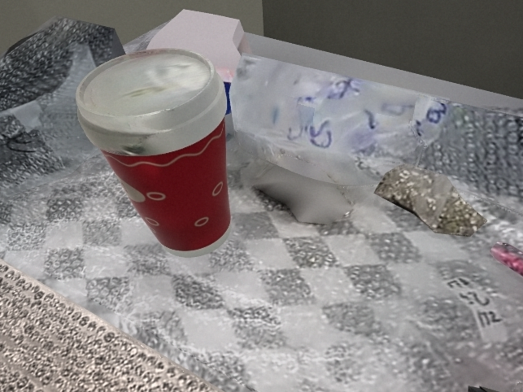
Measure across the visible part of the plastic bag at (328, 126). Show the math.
Actual size: about 18.2 cm
Edge pixels: (231, 105), (422, 147)
Size in pixels = sqrt((422 - 231)^2 + (147 - 105)^2) = 196 px
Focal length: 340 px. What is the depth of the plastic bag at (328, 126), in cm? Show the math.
Distance = focal length * actual size / size in pixels = 340 * 18.2 / 196 = 31.6 cm
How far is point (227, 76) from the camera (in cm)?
35.3
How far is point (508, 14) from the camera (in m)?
1.08
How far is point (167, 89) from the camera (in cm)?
18.9
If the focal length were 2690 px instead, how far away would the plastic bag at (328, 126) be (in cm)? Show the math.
Distance = focal length * actual size / size in pixels = 2690 * 18.2 / 196 = 249.8 cm
